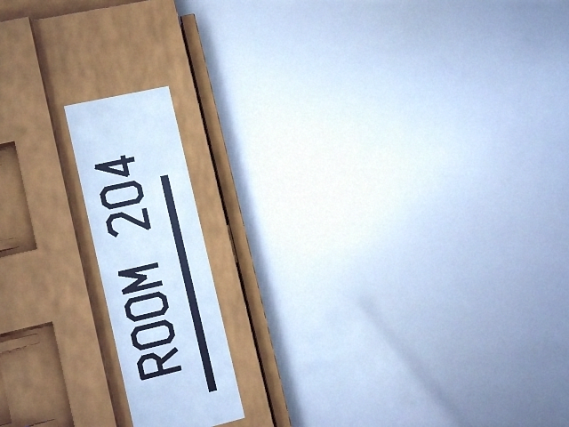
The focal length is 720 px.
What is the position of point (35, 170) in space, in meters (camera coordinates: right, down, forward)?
(-0.060, -0.010, 0.172)

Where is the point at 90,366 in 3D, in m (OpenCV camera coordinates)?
(-0.045, 0.036, 0.169)

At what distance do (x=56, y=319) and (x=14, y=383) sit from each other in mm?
18

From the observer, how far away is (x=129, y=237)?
176mm

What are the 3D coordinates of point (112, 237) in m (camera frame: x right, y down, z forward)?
(-0.042, 0.006, 0.175)

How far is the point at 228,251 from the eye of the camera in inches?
7.04

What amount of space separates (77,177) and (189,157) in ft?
0.091

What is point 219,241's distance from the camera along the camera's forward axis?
179 mm

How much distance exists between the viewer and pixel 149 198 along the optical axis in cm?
17.8

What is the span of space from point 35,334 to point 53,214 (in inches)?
1.13

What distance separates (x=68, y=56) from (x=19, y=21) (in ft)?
0.045

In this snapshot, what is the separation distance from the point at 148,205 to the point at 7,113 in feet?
0.131

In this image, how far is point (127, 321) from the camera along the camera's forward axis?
17.4 centimetres

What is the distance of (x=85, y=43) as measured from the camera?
7.09 inches

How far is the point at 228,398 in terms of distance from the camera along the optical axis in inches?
6.88

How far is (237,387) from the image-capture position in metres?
0.175

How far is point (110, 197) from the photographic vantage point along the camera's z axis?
0.579 feet

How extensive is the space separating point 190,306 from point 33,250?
0.039 meters
